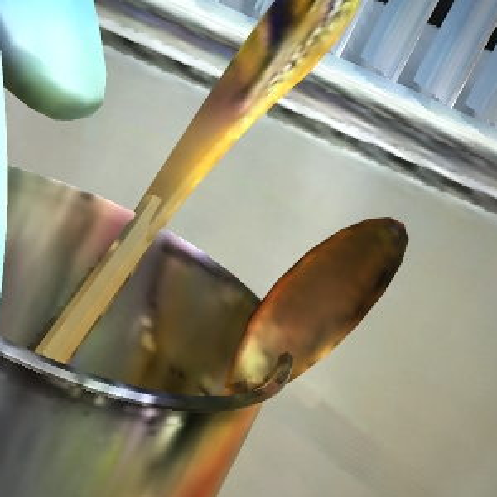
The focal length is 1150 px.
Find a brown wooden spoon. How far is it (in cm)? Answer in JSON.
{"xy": [373, 250], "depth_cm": 32.5}
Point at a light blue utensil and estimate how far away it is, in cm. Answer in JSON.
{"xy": [42, 73], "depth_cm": 37.8}
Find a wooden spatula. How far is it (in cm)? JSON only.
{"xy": [300, 22], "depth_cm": 39.1}
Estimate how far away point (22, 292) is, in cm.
39.1
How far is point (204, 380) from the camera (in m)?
0.37
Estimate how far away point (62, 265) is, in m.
0.39
